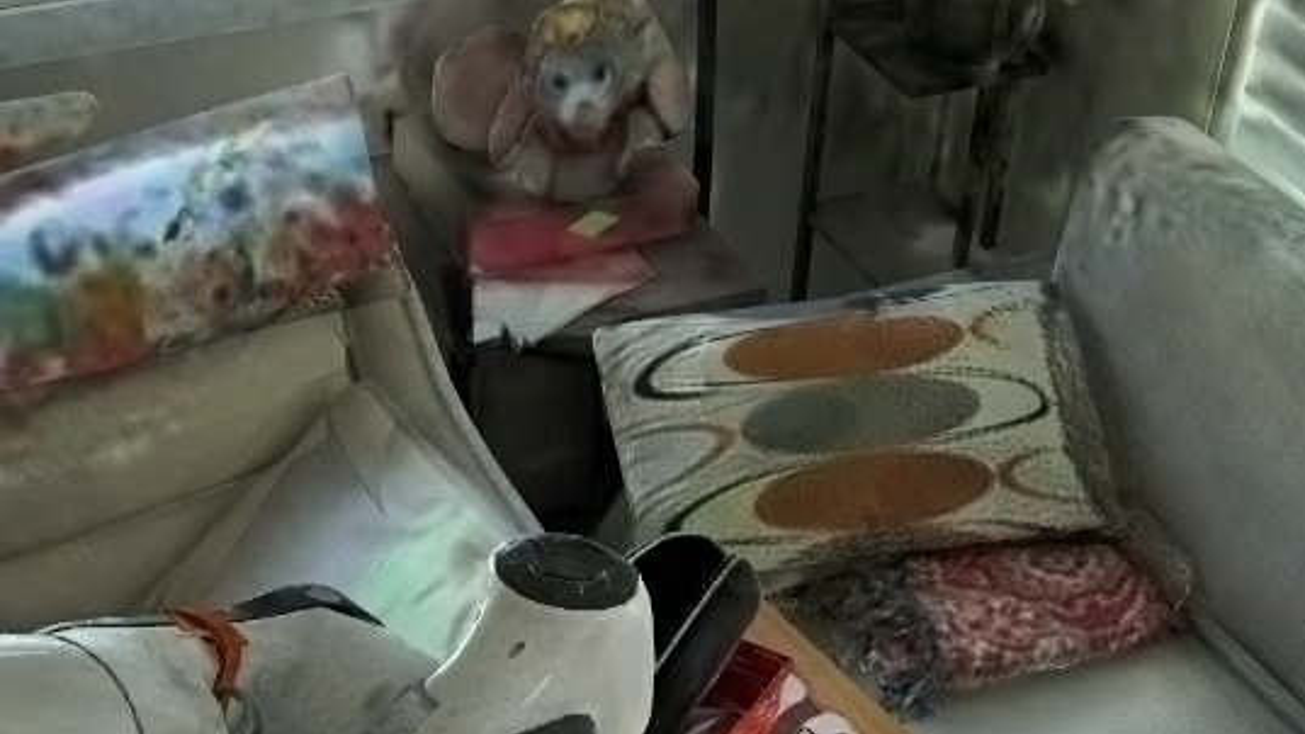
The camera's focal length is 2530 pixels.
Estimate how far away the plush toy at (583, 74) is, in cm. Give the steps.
Physical span: about 21.5 cm
Opposite edges: (569, 201), (592, 5)
Span in pixels = sqrt((592 - 569)^2 + (201 - 5)^2) = 197 px
Depth = focal length * physical span / span in pixels = 2530 * 21.5 / 197 = 276.1 cm
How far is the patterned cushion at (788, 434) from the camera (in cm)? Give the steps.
Physical span: about 50.8 cm
Opposite edges: (617, 455), (1093, 397)
Span in pixels = sqrt((1093 - 617)^2 + (455 - 397)^2) = 480 px
Depth = focal length * physical span / span in pixels = 2530 * 50.8 / 480 = 267.8 cm
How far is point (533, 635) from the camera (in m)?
1.142
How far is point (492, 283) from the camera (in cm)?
278.6
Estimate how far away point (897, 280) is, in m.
3.143
